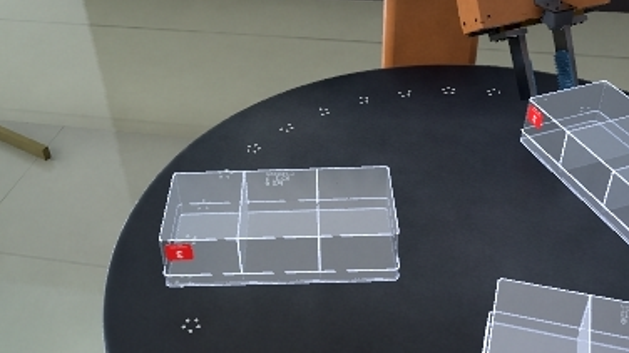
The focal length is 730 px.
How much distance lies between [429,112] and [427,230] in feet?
0.68

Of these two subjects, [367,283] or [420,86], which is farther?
[420,86]

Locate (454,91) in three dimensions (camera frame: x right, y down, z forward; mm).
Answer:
(171, -105, 900)

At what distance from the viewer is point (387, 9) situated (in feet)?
3.55

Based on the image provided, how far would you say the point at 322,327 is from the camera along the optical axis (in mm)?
607

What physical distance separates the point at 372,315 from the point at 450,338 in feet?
0.22

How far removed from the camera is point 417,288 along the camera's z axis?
640 mm

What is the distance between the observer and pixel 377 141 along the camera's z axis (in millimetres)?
820

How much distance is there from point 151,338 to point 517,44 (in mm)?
495

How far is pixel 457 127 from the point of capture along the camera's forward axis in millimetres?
837

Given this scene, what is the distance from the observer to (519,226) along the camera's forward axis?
701 millimetres

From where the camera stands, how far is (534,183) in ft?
2.47

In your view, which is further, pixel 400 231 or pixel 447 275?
pixel 400 231

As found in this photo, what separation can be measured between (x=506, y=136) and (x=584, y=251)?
0.624 ft

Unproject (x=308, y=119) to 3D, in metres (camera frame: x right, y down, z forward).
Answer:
(-0.007, -0.067, 0.859)

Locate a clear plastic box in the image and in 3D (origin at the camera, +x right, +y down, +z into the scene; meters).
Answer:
[586, 141], at (0.264, -0.034, 0.716)

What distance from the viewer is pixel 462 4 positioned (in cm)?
79.9

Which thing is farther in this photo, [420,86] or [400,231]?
[420,86]
